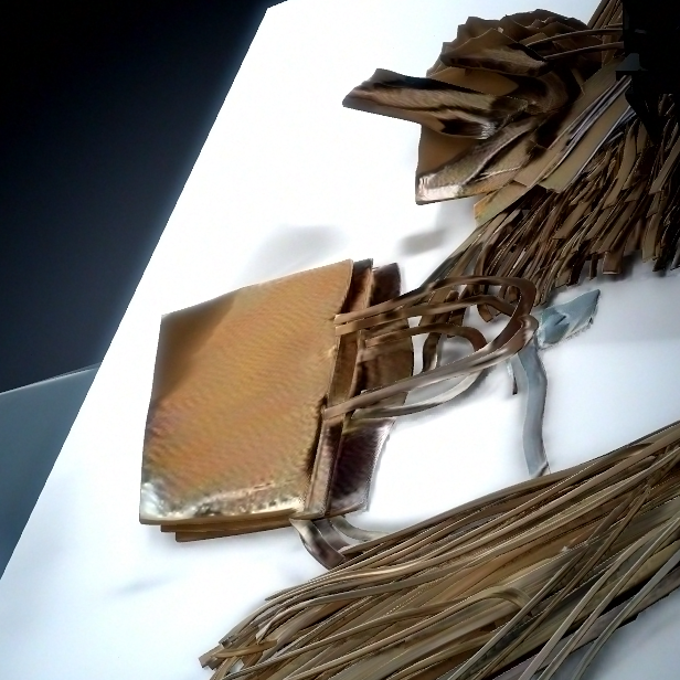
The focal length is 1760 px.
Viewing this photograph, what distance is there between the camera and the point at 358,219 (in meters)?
2.75

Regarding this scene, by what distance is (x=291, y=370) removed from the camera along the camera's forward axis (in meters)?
2.37

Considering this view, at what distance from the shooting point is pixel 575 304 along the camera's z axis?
2.26m

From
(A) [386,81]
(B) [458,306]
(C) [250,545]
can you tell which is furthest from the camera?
(A) [386,81]

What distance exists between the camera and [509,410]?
2.14 metres

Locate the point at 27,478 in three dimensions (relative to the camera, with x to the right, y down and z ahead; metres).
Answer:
(-0.482, 0.214, 2.718)

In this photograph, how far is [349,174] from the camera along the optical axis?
2894mm

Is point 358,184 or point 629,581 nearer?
point 629,581

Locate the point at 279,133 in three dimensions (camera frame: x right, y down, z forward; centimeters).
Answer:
(-10.8, -37.3, 317.3)

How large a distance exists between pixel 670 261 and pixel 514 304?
21.6cm

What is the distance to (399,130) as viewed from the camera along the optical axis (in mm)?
2944

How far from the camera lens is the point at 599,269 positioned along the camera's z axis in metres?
2.30

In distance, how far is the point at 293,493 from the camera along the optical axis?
2.13m

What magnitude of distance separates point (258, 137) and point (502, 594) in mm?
1568

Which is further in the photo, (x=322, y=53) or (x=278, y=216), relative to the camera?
(x=322, y=53)

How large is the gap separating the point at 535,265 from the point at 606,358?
250 mm

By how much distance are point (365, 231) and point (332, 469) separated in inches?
24.68
